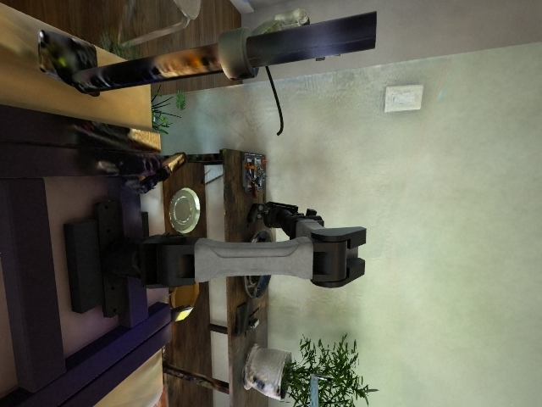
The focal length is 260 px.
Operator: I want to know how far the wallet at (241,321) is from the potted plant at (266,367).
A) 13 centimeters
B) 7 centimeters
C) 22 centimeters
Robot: C)
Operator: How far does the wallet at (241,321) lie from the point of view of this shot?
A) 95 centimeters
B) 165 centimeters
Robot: A)
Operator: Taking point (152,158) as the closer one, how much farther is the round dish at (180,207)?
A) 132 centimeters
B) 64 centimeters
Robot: B)
